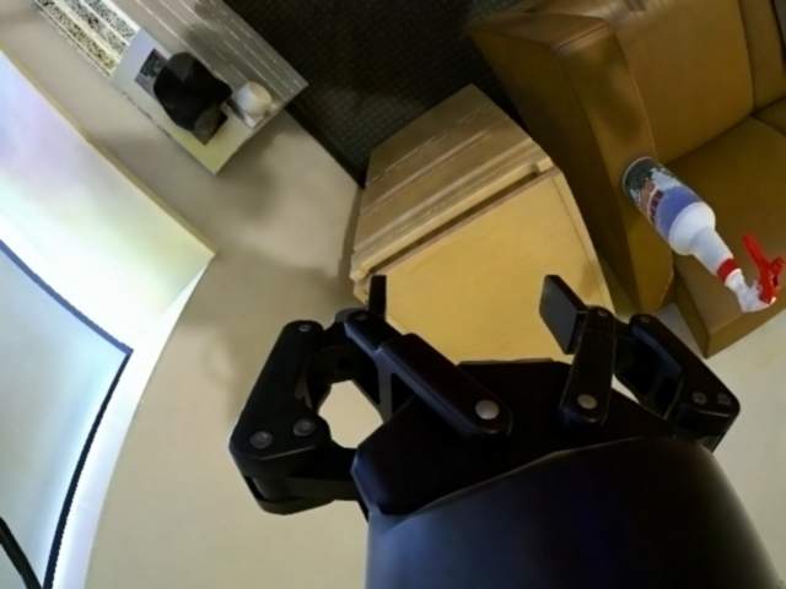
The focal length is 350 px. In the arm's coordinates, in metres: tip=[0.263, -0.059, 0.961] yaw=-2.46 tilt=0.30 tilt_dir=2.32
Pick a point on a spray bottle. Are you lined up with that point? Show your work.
Spray bottle: at (677, 214)
Where the gripper would land: (407, 61)
Gap right in the image ≈ 0.341 m
Gap up in the image ≈ -0.062 m
Image right, in the arm's axes = (cos(yaw), sin(yaw)) = (cos(-2.46), sin(-2.46)) = (-0.777, -0.630)
Image up, in the arm's axes = (-sin(yaw), cos(yaw)) = (0.630, -0.777)
Move = gap right × image right + gap up × image up = 0.341 × (-0.777, -0.630) + (-0.062) × (0.630, -0.777) = (-0.304, -0.167) m
New position = tip + move = (0.263, -0.059) + (-0.304, -0.167) = (-0.041, -0.226) m
Length of the move = √((-0.304)² + (-0.167)²) = 0.347 m
Lined up (within 0.02 m)? 0.347 ≥ 0.02, so no
